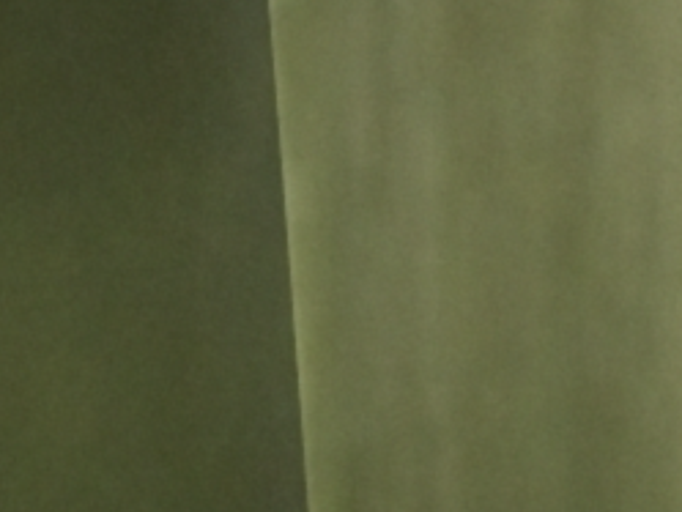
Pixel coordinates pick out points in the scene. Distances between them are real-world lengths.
distance from the point at 565,245 to the point at 138,316 is roughly 16.6 centimeters
From the lens, the point at 483,34 is about 38.4 centimeters away.
Of the point at 565,245 and the point at 223,58, the camera is closer to the point at 565,245.
Seen from the camera, the point at 138,316 lies at a depth of 54.4 centimeters.
